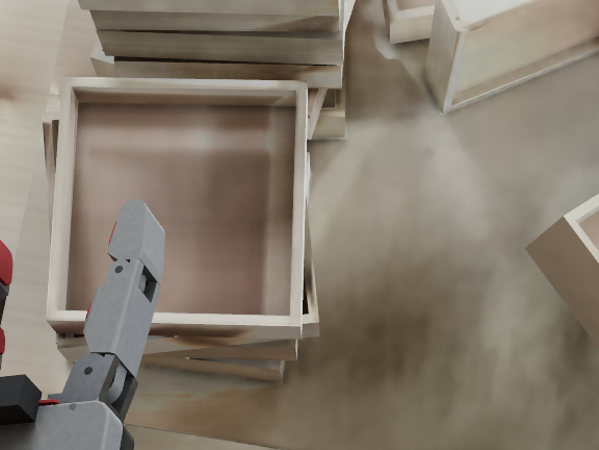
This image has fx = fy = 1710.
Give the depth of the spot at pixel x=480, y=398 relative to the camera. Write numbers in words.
one hundred fifty-four centimetres
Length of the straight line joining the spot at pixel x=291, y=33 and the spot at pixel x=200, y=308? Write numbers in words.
twenty-four centimetres
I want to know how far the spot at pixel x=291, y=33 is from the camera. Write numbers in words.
one hundred forty centimetres
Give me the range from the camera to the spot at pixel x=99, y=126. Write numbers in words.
one hundred forty-two centimetres
